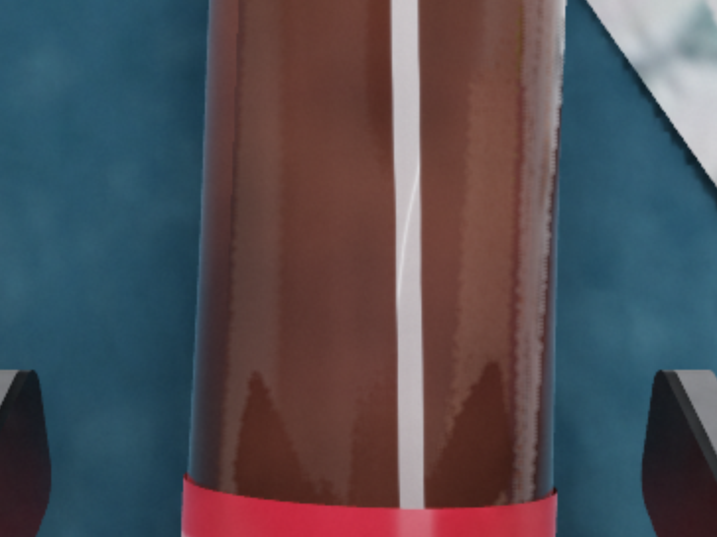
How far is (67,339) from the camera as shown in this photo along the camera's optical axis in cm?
21.8

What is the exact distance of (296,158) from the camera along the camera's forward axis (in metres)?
0.165

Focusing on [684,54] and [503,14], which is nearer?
[503,14]

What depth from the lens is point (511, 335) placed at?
0.168 meters

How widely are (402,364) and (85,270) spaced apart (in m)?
0.082

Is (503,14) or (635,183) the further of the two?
(635,183)

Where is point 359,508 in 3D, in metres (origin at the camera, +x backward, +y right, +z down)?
(-0.159, 0.000, 0.033)

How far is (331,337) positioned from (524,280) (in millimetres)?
30

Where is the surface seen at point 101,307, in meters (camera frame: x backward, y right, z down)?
(-0.218, -0.048, 0.007)

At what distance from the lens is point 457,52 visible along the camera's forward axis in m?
0.165

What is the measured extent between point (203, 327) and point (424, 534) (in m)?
0.046

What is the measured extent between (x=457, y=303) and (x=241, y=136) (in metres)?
0.040

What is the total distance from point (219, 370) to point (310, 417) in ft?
0.059

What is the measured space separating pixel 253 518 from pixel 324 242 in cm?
4.0

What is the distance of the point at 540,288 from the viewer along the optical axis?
0.573 feet

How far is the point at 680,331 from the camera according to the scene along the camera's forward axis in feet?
0.716

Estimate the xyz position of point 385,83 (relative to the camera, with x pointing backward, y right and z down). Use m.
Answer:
(-0.163, 0.004, -0.025)

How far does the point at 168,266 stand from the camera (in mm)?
219

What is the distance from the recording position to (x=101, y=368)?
0.218 metres

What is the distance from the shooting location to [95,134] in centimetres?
22.0
